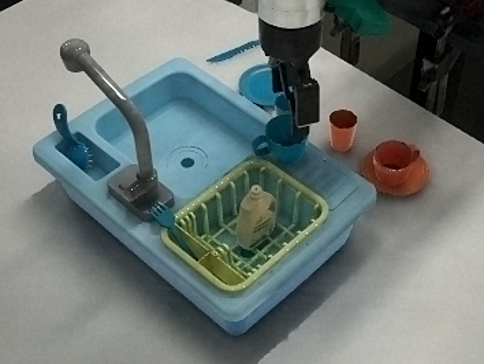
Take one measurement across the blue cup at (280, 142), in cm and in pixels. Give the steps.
True span ≈ 6.0 cm
Edge pixels: (265, 127), (297, 159)
Apparent span = √((297 - 265)² + (159 - 127)²) = 45 px
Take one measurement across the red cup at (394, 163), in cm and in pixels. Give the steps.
True span ≈ 6.6 cm
Edge pixels: (390, 184), (400, 141)
Apparent span = √((400 - 390)² + (184 - 141)²) = 44 px
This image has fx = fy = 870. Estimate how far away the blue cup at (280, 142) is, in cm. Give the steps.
Depth = focal length × true span / apparent span = 870 × 6.0 / 45 = 116.0 cm
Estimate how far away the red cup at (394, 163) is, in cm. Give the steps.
Depth = focal length × true span / apparent span = 870 × 6.6 / 44 = 130.5 cm
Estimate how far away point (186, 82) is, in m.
1.28
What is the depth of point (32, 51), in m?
1.44
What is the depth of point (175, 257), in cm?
103.4
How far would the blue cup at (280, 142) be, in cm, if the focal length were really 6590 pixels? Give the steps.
Depth = focal length × true span / apparent span = 6590 × 6.0 / 45 = 878.7 cm
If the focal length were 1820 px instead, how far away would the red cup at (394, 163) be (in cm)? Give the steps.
Depth = focal length × true span / apparent span = 1820 × 6.6 / 44 = 273.0 cm
